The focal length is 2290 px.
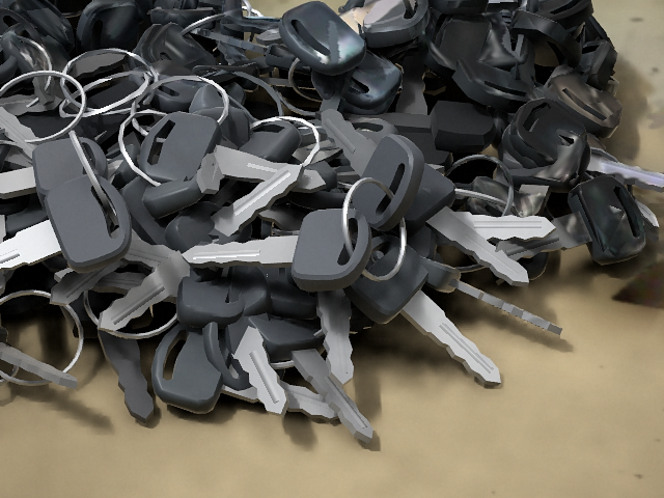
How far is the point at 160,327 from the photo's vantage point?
2.104ft

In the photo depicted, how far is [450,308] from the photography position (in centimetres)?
65.1

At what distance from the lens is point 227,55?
0.695 meters

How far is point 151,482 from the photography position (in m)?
0.600

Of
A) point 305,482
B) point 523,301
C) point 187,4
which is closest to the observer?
point 305,482

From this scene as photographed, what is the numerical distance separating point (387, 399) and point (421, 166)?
0.211ft

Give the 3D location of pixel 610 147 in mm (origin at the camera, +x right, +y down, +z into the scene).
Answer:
(86, -31, 704)

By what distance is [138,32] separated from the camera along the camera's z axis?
2.342ft

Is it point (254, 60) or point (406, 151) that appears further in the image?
point (254, 60)

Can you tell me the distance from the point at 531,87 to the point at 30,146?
0.508 feet

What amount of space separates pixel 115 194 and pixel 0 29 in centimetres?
9.8

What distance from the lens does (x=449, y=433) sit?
0.616 metres

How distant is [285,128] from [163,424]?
93mm

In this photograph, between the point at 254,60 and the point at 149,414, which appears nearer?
the point at 149,414

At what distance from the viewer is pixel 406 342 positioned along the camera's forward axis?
2.101ft

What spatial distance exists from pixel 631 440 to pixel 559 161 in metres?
0.092

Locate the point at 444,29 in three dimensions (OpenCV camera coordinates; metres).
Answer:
(0.034, -0.066, 0.686)

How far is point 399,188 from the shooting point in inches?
24.48

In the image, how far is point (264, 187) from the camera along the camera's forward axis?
24.82 inches

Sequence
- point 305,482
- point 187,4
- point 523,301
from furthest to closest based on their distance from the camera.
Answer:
point 187,4 > point 523,301 > point 305,482

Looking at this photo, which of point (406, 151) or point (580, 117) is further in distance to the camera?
point (580, 117)

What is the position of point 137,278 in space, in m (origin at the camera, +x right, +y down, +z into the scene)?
(-0.053, 0.008, 0.626)

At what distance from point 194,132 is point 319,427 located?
9.1 cm
